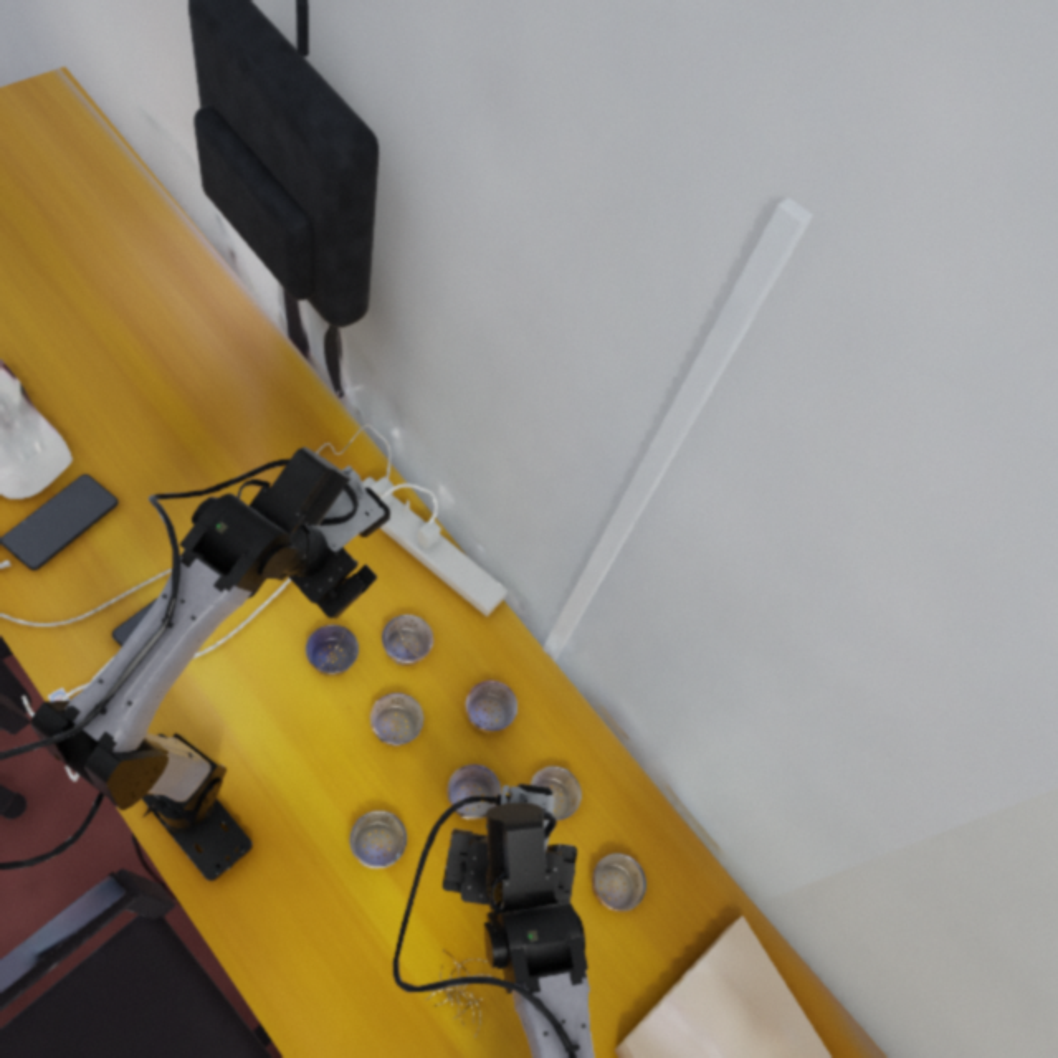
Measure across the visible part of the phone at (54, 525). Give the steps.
True size ≈ 15.8 cm
Edge pixels: (15, 556), (104, 486)
Size in the image = √((104 − 15)² + (556 − 486)²) = 113 px
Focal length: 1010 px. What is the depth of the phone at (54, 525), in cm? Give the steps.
Distance = focal length × true size / size in the image = 1010 × 15.8 / 113 = 141.2 cm
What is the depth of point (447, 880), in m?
1.097
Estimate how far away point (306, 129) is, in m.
1.152
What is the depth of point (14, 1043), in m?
1.418
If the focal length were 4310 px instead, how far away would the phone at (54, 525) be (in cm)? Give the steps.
Distance = focal length × true size / size in the image = 4310 × 15.8 / 113 = 602.6 cm
